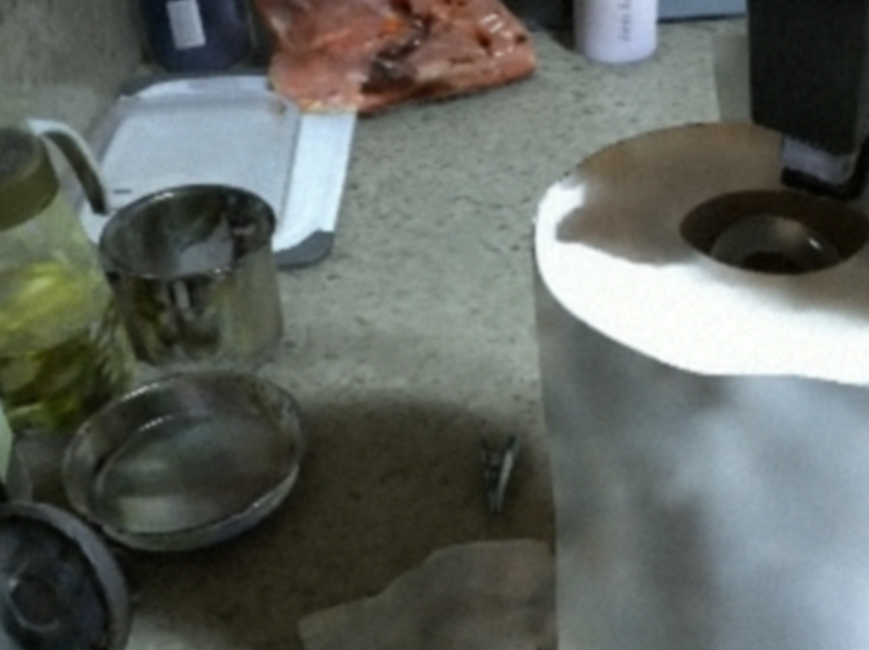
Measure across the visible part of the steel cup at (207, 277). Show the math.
True size: about 9.1 cm
Opposite edges: (123, 283), (277, 273)
Size in pixels = sqrt((277 - 123)^2 + (283 - 273)^2) = 154 px
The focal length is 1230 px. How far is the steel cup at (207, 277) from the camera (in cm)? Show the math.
Distance = focal length * true size / size in pixels = 1230 * 9.1 / 154 = 72.7 cm
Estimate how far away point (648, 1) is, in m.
1.061
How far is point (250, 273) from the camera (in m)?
0.741
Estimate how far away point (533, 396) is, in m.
0.751
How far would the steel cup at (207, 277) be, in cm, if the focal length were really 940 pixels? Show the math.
Distance = focal length * true size / size in pixels = 940 * 9.1 / 154 = 55.5 cm
